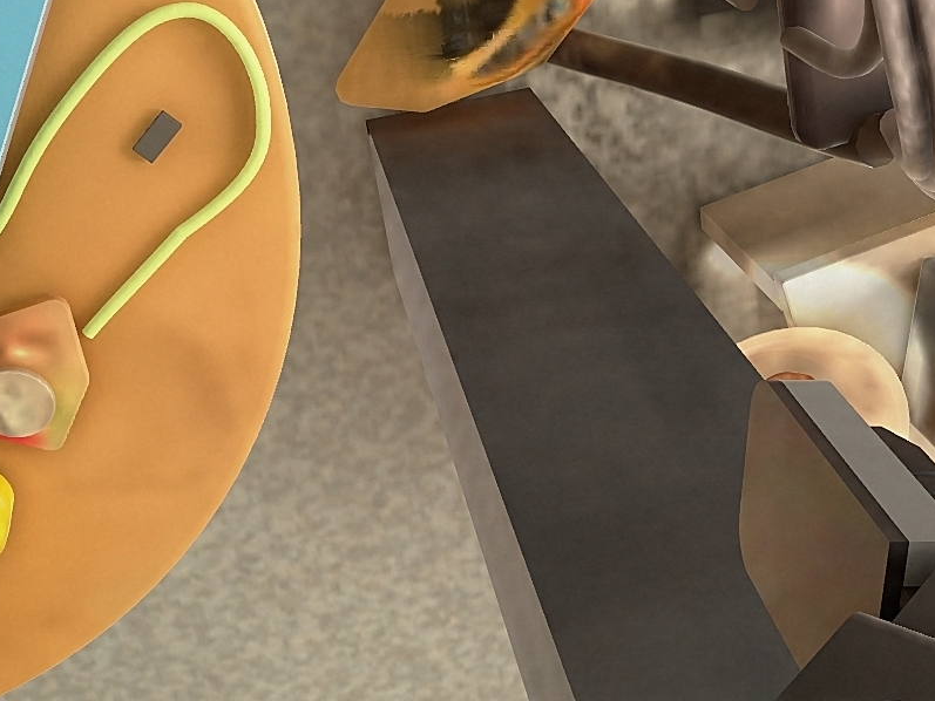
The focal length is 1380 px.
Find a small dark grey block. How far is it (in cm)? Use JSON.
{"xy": [147, 148], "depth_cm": 32.8}
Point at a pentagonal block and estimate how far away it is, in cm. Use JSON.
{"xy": [41, 342], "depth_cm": 34.2}
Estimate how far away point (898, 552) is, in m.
0.110
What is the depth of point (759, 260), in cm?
109.1
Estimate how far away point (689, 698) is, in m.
0.480
